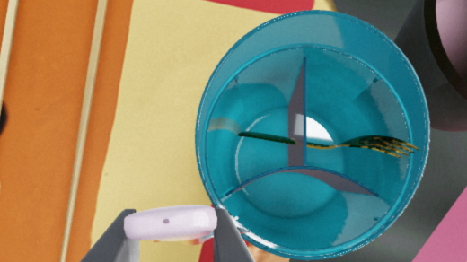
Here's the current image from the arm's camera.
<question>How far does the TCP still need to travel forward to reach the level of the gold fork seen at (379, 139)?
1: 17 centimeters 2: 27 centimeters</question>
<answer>1</answer>
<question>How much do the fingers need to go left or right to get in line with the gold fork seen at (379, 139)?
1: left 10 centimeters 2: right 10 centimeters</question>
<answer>2</answer>
